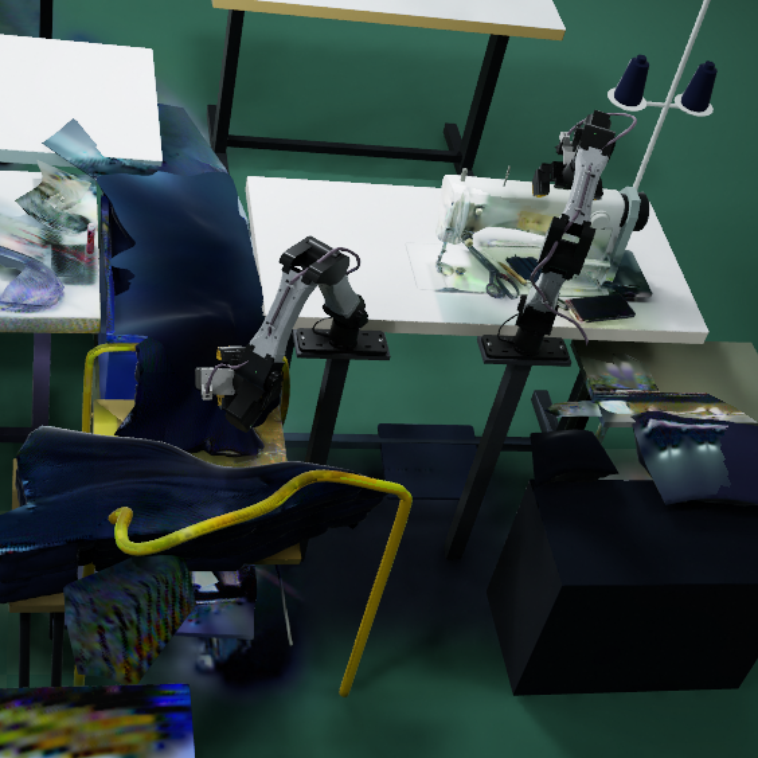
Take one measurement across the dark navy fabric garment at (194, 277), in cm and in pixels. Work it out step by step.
Actual size ≈ 29.5 cm
Endpoints: (129, 284), (257, 272)
Size in pixels = √((257 - 129)² + (284 - 272)²) = 129 px
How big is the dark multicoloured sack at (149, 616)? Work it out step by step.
Actual size ≈ 24.2 cm
Endpoints: (68, 635), (194, 607)
Size in pixels = √((194 - 68)² + (635 - 607)²) = 129 px
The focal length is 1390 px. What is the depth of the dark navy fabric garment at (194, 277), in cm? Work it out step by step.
Depth = focal length · actual size / size in pixels = 1390 · 29.5 / 129 = 317.9 cm
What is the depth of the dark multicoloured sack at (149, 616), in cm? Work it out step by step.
Depth = focal length · actual size / size in pixels = 1390 · 24.2 / 129 = 260.8 cm
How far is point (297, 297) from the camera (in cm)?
267.1
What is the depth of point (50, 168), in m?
3.314
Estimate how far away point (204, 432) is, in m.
3.039
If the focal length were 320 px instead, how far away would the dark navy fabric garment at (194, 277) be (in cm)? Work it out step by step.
Depth = focal length · actual size / size in pixels = 320 · 29.5 / 129 = 73.2 cm
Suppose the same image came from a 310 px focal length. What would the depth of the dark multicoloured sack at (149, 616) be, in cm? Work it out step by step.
Depth = focal length · actual size / size in pixels = 310 · 24.2 / 129 = 58.2 cm
